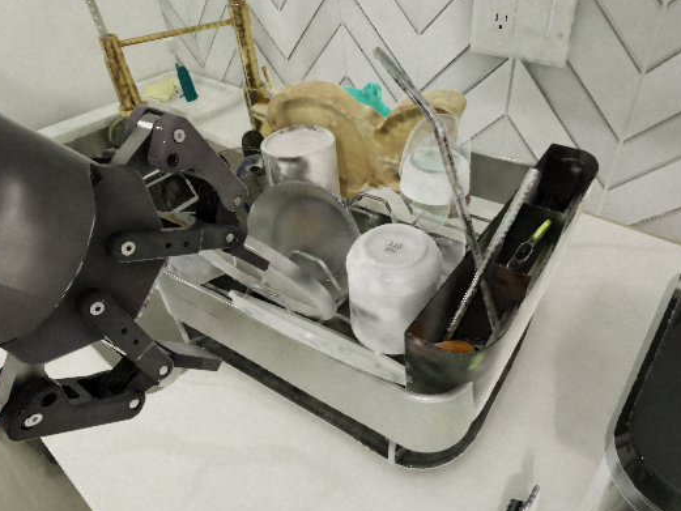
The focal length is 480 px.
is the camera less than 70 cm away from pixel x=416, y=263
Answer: Yes
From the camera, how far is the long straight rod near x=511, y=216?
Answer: 34.4 cm
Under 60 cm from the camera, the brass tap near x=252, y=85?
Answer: No
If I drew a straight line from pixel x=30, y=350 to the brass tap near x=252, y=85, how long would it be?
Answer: 75.2 cm
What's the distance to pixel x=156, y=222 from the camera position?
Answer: 20.5 cm
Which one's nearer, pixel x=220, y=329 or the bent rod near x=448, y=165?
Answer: The bent rod near x=448, y=165
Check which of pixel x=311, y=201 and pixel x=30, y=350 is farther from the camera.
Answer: Pixel x=311, y=201
